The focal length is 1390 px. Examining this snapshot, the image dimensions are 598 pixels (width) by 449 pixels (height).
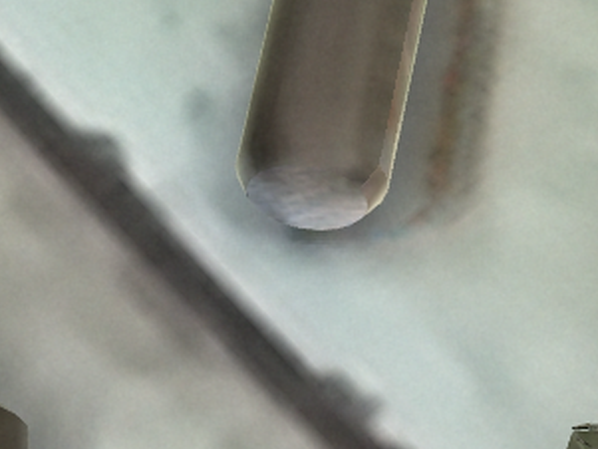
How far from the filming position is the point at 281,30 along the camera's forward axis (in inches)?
5.41

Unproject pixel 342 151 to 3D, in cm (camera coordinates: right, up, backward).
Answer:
(0.4, 0.7, -12.9)

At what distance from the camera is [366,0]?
0.447 ft

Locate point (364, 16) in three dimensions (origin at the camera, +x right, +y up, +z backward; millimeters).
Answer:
(6, 20, -135)

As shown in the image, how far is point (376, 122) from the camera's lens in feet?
0.432

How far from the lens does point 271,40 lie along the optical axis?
5.45 inches

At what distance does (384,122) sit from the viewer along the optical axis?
133mm

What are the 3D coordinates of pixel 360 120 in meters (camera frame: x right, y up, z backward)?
(0.006, 0.010, -0.130)

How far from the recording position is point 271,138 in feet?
0.426

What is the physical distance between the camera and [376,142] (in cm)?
13.1

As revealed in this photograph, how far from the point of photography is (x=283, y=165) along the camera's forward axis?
0.424ft

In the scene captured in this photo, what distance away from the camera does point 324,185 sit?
13.1 cm

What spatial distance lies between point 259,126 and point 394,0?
0.019 meters
